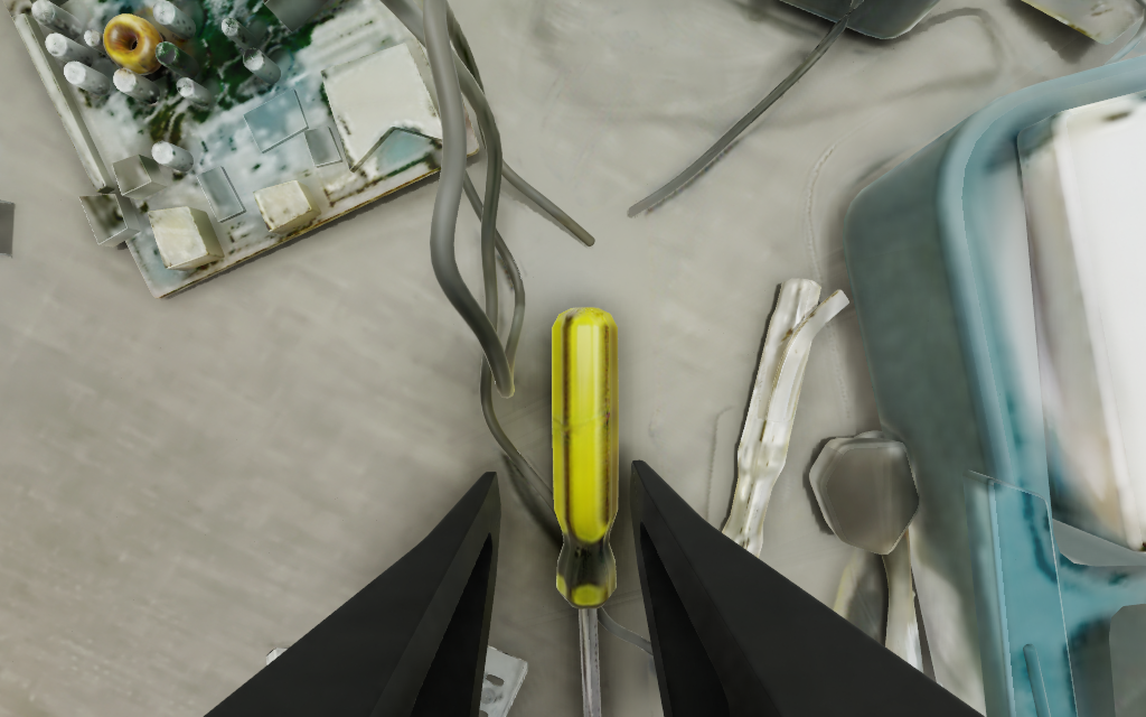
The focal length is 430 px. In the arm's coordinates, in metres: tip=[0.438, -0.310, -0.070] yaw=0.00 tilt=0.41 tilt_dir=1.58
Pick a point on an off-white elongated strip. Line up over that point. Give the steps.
Off-white elongated strip: at (799, 316)
Where the gripper would land: (564, 472)
Error right in the picture ≈ 0.071 m
Error up in the picture ≈ 0.043 m
Picture right, in the arm's axes = (cos(yaw), sin(yaw)) = (cos(0.00), sin(0.00)) = (1.000, 0.000)
Picture up, in the arm's axes = (-sin(yaw), cos(yaw)) = (0.000, 1.000)
Move = error right × picture right + error up × picture up = 0.071 × (1.000, 0.000) + 0.043 × (0.000, 1.000) = (0.071, 0.043) m
Goal = tip + move = (0.438, -0.310) + (0.071, 0.043) = (0.509, -0.267) m
Length of the move = √(0.071² + 0.043²) = 0.083 m
Already lined up (within 0.02 m)? 0.083 ≥ 0.02, so no
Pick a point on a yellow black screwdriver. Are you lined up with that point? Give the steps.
Yellow black screwdriver: at (574, 417)
Where the gripper would land: (564, 472)
Error right in the picture ≈ 0.003 m
Error up in the picture ≈ 0.017 m
Picture right, in the arm's axes = (cos(yaw), sin(yaw)) = (cos(0.00), sin(0.00)) = (1.000, 0.000)
Picture up, in the arm's axes = (-sin(yaw), cos(yaw)) = (0.000, 1.000)
Move = error right × picture right + error up × picture up = 0.003 × (1.000, 0.000) + 0.017 × (0.000, 1.000) = (0.003, 0.017) m
Goal = tip + move = (0.438, -0.310) + (0.003, 0.017) = (0.441, -0.293) m
Length of the move = √(0.003² + 0.017²) = 0.017 m
Lined up (within 0.02 m)? 0.017 < 0.02, so yes
